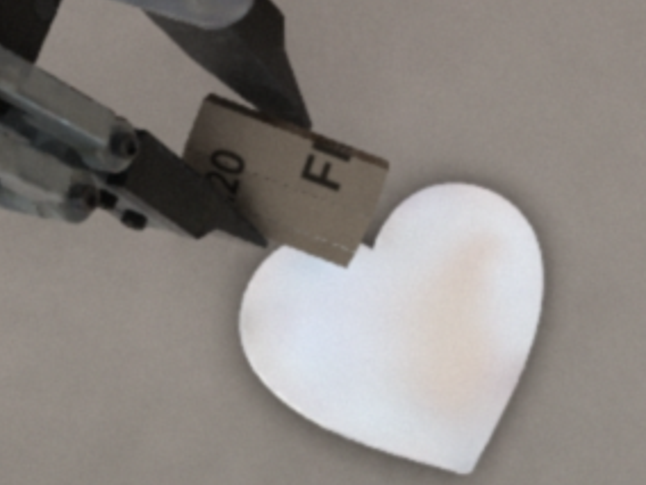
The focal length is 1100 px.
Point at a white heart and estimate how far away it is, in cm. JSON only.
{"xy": [449, 331], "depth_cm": 31.2}
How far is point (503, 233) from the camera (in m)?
0.32
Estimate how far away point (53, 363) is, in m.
0.31
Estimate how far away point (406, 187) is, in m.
0.32
